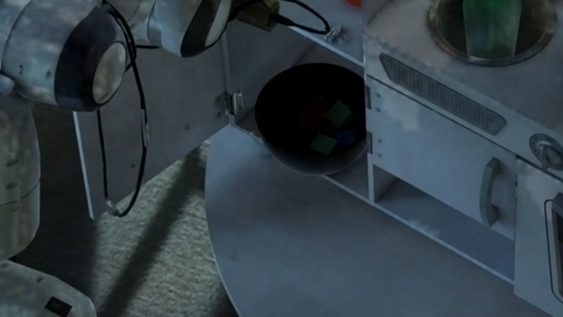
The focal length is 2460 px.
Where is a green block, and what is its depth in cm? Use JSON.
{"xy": [336, 115], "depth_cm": 349.8}
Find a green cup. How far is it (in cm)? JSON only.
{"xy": [482, 17], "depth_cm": 314.4}
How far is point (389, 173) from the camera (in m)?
3.435
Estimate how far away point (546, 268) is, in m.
3.239
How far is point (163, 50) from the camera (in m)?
3.331
